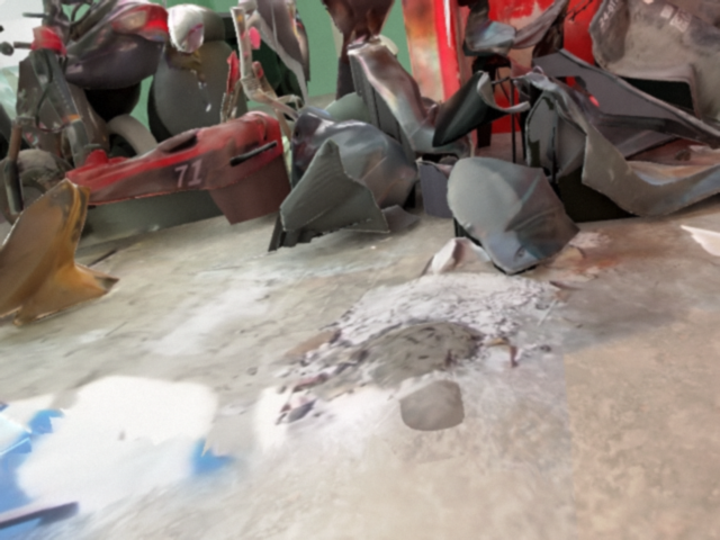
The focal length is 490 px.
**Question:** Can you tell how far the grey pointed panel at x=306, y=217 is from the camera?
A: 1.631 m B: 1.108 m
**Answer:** B

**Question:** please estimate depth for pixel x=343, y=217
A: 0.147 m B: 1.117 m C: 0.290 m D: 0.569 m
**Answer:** B

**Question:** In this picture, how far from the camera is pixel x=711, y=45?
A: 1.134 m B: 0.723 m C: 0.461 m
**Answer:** A

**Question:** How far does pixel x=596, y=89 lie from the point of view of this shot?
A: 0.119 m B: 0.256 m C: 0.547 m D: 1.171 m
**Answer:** D

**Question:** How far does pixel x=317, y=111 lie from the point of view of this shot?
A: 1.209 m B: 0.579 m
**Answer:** A

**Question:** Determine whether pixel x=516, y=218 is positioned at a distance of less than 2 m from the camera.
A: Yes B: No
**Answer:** A

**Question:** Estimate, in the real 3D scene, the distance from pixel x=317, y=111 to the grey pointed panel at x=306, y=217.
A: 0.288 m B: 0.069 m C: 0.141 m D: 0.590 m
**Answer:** A

